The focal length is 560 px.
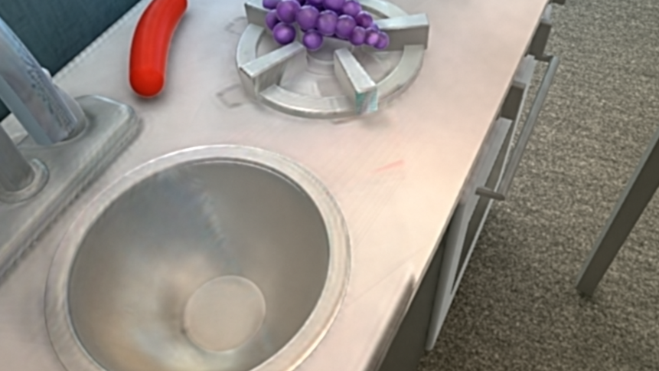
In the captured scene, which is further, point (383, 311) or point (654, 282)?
point (654, 282)

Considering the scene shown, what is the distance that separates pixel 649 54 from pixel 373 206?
3.430 ft

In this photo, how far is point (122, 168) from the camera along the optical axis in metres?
0.339

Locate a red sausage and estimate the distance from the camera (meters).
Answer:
(143, 71), 0.357 meters

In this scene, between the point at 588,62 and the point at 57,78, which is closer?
the point at 57,78

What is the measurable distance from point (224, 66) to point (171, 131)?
67 mm

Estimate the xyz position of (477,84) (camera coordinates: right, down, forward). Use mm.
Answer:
(97, -66, 366)

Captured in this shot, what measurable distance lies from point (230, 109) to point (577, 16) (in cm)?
107.1

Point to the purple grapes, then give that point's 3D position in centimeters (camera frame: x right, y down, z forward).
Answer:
(323, 4), at (-0.4, -11.7, 36.0)

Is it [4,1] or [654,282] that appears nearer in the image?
[4,1]

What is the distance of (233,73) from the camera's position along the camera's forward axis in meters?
0.387

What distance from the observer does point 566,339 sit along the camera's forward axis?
76.6cm

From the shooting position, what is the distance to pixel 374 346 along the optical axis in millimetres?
262

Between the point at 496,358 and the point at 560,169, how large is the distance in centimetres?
36.4

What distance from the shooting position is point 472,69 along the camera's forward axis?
14.78 inches

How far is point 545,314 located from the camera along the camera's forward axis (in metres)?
0.790

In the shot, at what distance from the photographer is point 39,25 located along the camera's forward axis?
1.338ft

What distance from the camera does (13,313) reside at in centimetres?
28.3

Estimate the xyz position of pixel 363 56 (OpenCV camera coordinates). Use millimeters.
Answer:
(24, -90, 388)
